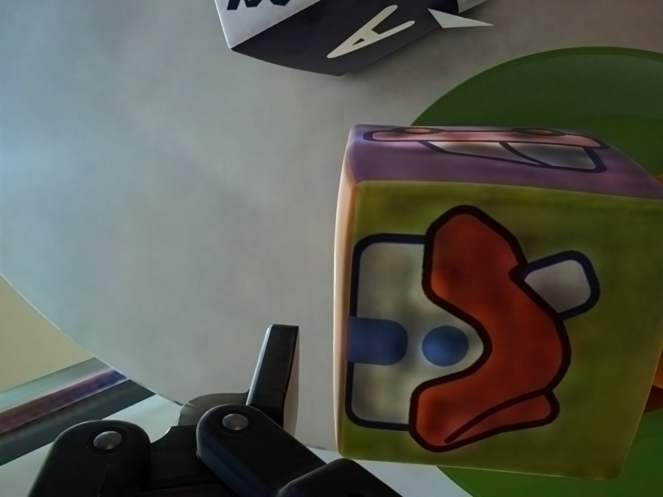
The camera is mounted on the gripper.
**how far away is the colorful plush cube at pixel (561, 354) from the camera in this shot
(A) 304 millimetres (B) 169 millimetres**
B

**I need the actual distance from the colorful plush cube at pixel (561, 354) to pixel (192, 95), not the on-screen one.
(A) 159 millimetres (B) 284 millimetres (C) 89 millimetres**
B

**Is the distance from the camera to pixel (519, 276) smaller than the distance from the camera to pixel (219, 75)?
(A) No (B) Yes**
B

